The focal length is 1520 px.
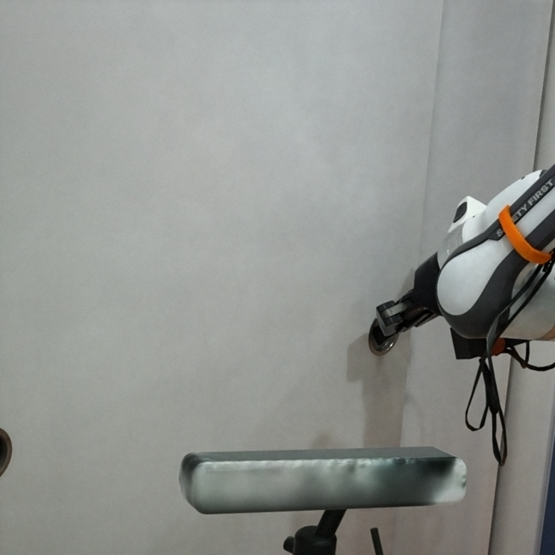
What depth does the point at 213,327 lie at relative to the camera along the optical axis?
166.2 cm

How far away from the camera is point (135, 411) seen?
1.607 meters

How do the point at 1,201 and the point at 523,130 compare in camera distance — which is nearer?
the point at 1,201

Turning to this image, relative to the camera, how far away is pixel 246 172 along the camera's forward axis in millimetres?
1638

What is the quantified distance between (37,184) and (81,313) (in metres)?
0.152

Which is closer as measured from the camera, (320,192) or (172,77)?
(172,77)

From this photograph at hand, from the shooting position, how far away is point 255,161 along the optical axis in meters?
1.644

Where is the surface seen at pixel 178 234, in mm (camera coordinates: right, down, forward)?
(-103, -44, 1587)

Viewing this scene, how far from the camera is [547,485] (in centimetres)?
224.1

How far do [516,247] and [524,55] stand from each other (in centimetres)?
58.6

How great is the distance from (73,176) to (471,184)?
2.365 feet

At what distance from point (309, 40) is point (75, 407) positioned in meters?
0.473

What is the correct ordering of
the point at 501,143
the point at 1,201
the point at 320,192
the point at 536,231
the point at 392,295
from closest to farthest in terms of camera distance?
the point at 1,201 < the point at 536,231 < the point at 320,192 < the point at 392,295 < the point at 501,143

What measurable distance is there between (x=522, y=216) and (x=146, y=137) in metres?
0.387

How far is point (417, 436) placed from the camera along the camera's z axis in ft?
6.828

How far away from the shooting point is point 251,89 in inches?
63.43

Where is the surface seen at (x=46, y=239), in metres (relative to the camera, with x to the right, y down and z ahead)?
(-0.222, -0.036, 1.459)

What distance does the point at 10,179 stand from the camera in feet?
4.622

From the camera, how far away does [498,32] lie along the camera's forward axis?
6.500 ft

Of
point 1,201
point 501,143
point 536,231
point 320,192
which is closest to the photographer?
point 1,201

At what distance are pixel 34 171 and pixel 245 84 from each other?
0.282 meters

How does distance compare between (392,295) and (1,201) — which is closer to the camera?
(1,201)

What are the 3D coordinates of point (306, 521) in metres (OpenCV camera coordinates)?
(0.036, 0.301, 1.876)
